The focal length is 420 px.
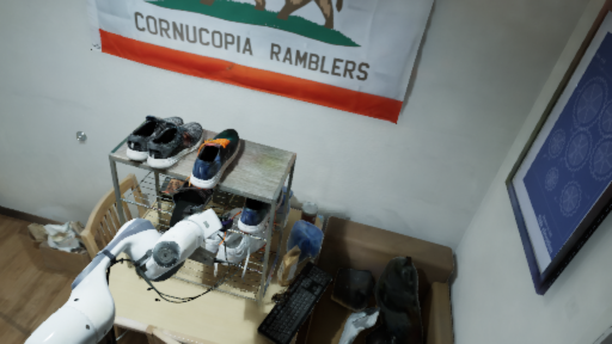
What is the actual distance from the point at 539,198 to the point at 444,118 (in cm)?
54.4

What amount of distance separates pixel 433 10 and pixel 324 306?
152.4 centimetres

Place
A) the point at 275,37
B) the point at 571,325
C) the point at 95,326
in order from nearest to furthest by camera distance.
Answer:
the point at 95,326 < the point at 571,325 < the point at 275,37

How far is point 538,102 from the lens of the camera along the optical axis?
1.68m

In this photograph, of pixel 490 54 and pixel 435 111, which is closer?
pixel 490 54

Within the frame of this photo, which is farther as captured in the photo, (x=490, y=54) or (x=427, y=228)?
(x=427, y=228)

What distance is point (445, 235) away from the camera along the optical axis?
2.23m

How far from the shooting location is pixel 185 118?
2144 millimetres

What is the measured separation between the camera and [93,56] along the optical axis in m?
2.04

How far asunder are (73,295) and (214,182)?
58.9 centimetres

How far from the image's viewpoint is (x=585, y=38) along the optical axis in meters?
1.39

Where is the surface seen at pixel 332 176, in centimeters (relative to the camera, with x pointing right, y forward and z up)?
(13.9, 215.7, -2.2)

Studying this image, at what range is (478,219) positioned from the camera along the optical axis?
203.7cm

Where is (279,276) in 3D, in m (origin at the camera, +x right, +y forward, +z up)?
(-0.123, 1.910, -0.478)

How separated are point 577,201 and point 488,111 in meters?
0.65

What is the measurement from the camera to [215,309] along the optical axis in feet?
5.84

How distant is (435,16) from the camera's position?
63.15 inches
